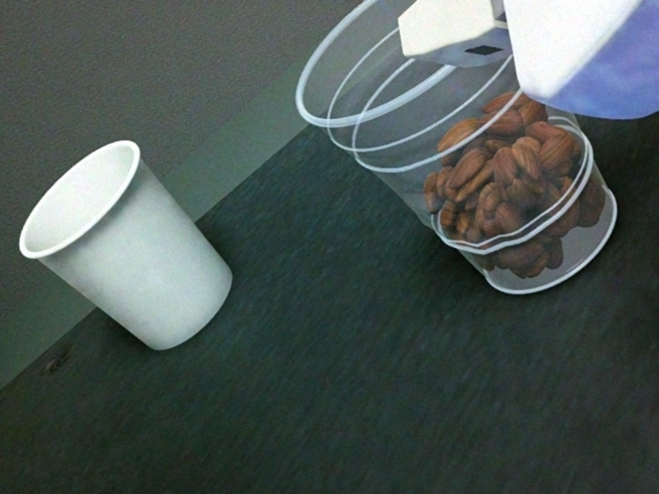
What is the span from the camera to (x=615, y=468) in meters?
0.42

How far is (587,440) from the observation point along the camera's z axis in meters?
0.44

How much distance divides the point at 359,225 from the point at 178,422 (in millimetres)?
137

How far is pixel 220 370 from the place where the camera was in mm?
619

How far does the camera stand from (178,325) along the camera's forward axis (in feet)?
2.15

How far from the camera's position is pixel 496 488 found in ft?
1.47

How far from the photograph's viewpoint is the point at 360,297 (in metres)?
0.59

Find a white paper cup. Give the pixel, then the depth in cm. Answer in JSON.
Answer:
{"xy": [157, 270], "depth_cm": 63.5}

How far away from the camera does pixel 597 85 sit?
294 mm

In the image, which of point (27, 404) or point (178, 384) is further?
point (27, 404)

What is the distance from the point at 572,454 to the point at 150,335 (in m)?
0.29

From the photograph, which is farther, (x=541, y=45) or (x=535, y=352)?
(x=535, y=352)

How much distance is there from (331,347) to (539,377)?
0.13 metres

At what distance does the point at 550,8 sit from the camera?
29.9cm

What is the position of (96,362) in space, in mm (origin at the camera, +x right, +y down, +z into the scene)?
(-136, 67, 708)

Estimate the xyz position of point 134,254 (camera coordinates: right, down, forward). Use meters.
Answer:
(-0.101, 0.004, 0.626)

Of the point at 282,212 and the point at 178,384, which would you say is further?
the point at 282,212

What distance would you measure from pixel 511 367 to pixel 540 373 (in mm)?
15
